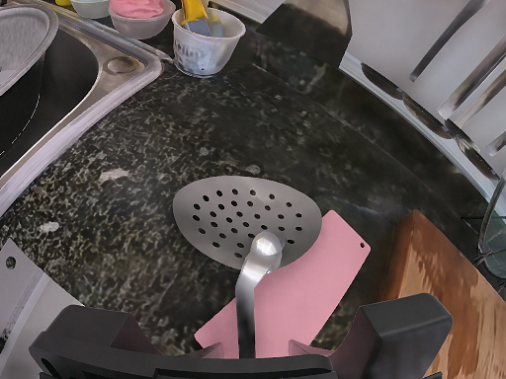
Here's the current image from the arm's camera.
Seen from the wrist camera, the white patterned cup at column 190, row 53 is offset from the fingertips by 68 mm left.
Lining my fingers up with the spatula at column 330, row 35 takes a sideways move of 70 mm right.
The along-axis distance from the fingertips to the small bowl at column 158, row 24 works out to 212 mm.
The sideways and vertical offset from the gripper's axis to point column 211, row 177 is 35 mm left and 81 mm up.
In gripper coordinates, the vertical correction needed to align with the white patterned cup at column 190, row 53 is 202 mm up.
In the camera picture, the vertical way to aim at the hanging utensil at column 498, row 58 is up.
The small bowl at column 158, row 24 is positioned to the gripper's left.
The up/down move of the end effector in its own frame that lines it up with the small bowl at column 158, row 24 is 257 mm up.
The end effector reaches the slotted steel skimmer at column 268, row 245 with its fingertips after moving 8 mm right, 51 mm up and 40 mm forward.
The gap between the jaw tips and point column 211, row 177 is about 135 mm.
